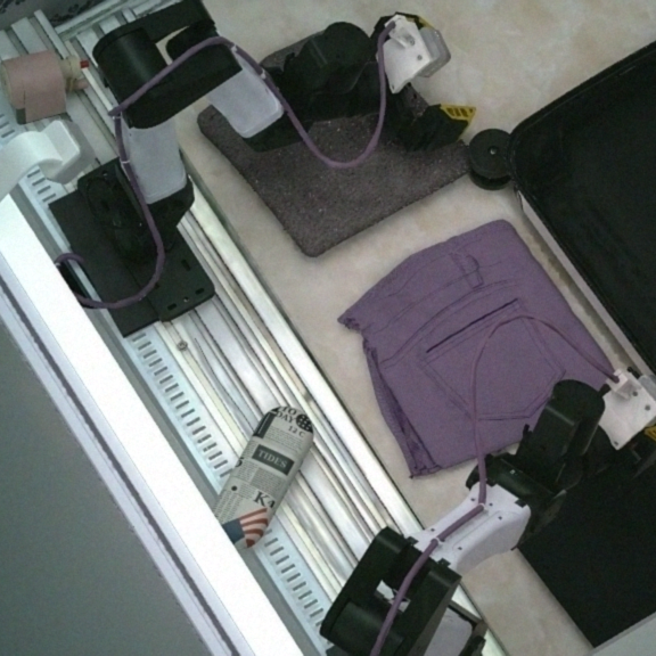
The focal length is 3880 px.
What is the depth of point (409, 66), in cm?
420.5
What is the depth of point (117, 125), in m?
4.01
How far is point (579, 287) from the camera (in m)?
4.29
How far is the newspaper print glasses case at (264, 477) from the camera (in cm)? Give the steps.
True size ≈ 6.2 cm
Edges: (236, 462), (287, 490)
Apparent size = √((287 − 236)² + (490 − 462)²) = 58 px
Depth = focal length × true size ÷ apparent size = 3880 × 6.2 ÷ 58 = 414.8 cm
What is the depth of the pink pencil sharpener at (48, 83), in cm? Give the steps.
True size ≈ 8.8 cm
Edges: (3, 94), (80, 76)
Apparent size = √((80 − 3)² + (94 − 76)²) = 79 px
Depth = focal length × true size ÷ apparent size = 3880 × 8.8 ÷ 79 = 432.2 cm
